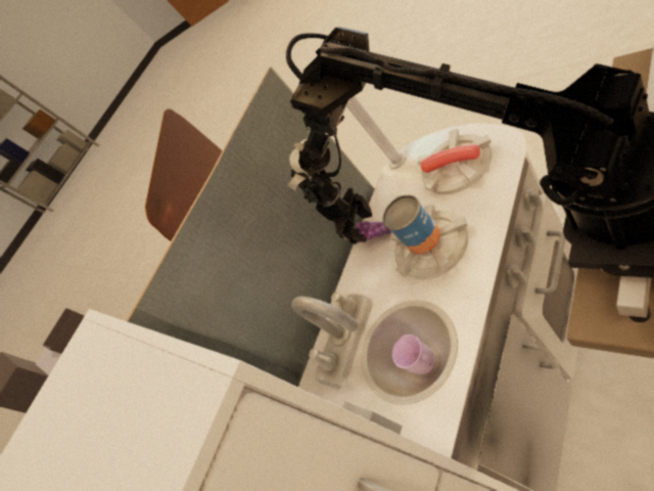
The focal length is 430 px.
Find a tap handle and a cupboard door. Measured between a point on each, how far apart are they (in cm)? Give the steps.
Tap handle: at (317, 355), depth ≈ 67.1 cm
Cupboard door: at (533, 410), depth ≈ 71.7 cm
Gap across the image ≈ 37.6 cm
Depth gap = 71.7 - 67.1 = 4.6 cm
Distance = √(gap across the image² + depth gap²) = √(37.6² + 4.6²) = 37.9 cm
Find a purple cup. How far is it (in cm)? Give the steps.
Pixel: (404, 351)
Opposite edges: (394, 345), (434, 365)
Size in the image = √((434 - 394)² + (365 - 345)²) = 45 px
Real size ≈ 6.7 cm
Distance from the camera = focal length × real size / size in the image = 430 × 6.7 / 45 = 64.0 cm
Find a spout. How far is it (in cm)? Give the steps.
Pixel: (300, 306)
Opposite edges: (296, 297), (351, 332)
Size in the image = √((351 - 296)² + (332 - 297)²) = 65 px
Real size ≈ 9.3 cm
Distance from the camera = focal length × real size / size in the image = 430 × 9.3 / 65 = 61.5 cm
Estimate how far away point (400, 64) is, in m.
0.386
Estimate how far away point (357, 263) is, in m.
0.811
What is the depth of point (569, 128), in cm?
33.1
